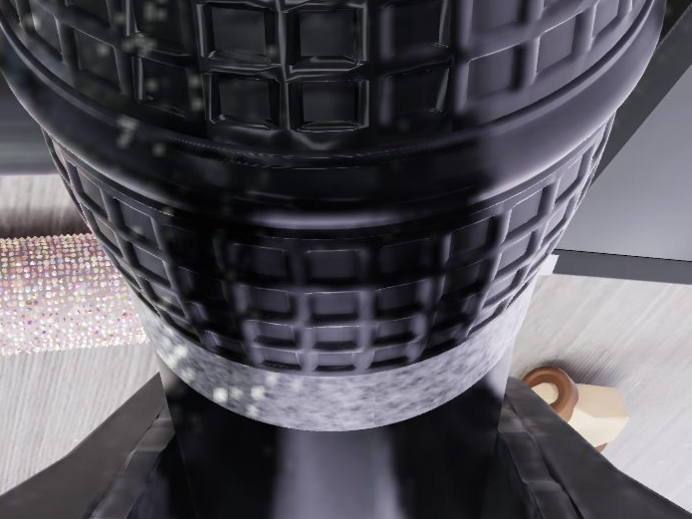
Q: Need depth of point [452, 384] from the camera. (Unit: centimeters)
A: 9.6cm or so.
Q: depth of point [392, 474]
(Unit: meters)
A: Roughly 0.105m from the viewpoint.
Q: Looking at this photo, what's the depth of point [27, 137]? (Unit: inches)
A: Close to 12.6in.
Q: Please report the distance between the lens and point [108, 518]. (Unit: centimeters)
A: Its depth is about 9.5cm.
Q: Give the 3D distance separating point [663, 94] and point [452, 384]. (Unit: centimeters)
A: Around 22.4cm.
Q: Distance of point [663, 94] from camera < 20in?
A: yes
